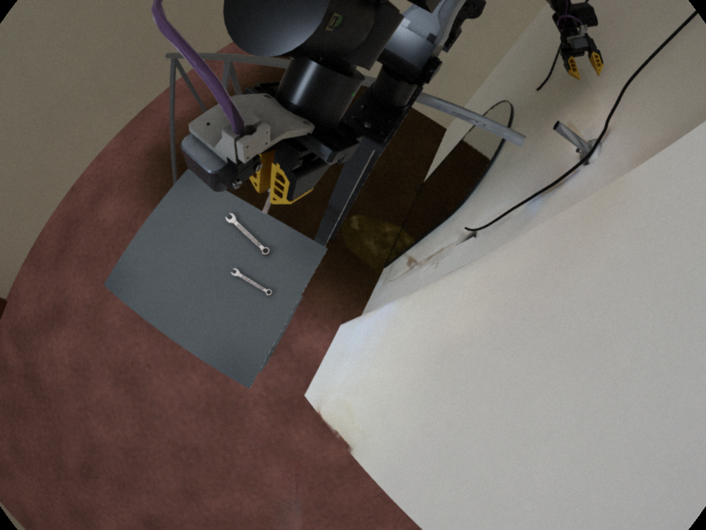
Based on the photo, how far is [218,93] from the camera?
0.111m

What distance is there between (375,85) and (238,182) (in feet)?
1.154

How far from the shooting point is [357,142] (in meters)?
0.216

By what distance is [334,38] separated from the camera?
10.8 cm

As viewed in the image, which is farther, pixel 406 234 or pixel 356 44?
pixel 406 234

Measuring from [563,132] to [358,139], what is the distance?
1.817ft

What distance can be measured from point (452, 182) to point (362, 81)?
4.756 feet

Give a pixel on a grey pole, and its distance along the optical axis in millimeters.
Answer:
[511,133], 577 millimeters

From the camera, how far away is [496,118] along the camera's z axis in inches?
50.17

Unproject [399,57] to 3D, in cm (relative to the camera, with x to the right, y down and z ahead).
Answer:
(6.0, -26.9, 31.4)

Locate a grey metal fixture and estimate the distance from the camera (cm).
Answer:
[558, 128], 48.3 cm

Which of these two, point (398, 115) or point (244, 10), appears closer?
point (244, 10)

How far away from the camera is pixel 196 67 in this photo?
3.95 inches

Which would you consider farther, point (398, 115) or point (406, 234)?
point (406, 234)

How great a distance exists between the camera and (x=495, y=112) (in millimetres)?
1335

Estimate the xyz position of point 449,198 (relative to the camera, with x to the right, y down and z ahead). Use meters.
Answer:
(0.486, -0.336, 1.409)

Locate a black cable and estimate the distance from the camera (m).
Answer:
[609, 119], 0.420 m

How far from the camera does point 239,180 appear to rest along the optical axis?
159mm

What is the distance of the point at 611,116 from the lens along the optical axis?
417mm

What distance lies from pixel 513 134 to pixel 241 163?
2.169ft
